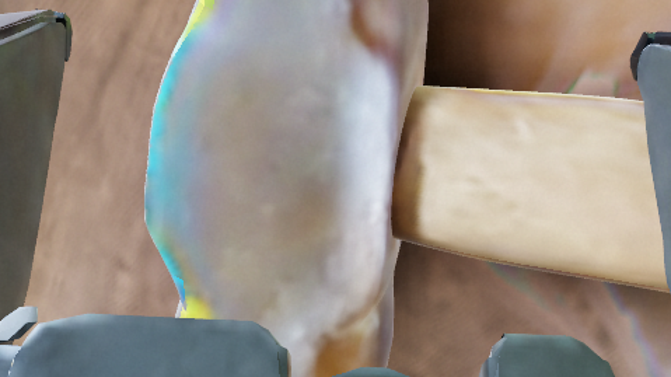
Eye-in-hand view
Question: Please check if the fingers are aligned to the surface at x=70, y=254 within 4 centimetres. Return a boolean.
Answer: false

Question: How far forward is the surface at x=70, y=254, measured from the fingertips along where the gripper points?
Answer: 5.9 centimetres

